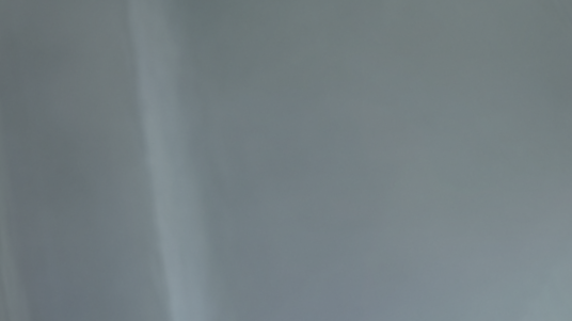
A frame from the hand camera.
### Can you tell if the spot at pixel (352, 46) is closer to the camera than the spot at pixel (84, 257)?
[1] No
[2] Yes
1

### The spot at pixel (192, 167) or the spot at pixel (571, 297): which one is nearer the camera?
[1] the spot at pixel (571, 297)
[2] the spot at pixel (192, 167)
2

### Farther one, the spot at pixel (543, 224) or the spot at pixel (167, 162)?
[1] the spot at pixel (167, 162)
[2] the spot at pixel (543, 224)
2

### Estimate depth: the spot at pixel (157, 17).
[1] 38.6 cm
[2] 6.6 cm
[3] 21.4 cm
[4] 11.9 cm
3

